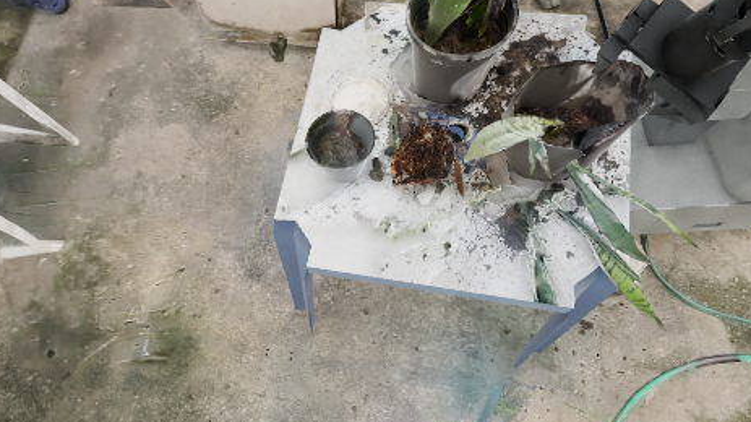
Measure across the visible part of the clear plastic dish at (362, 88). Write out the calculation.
Actual size ~ 14.0 cm
Edges: (329, 80), (392, 98)
Size in the image = sqrt((392 - 329)**2 + (98 - 80)**2) = 66 px
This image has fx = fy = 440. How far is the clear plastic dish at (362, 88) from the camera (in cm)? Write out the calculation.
Depth = focal length * actual size / size in the image = 440 * 14.0 / 66 = 93.3 cm
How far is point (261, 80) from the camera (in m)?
1.731
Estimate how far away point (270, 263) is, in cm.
149.0
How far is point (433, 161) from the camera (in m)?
0.831
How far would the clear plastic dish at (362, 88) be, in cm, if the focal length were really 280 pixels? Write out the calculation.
Depth = focal length * actual size / size in the image = 280 * 14.0 / 66 = 59.4 cm
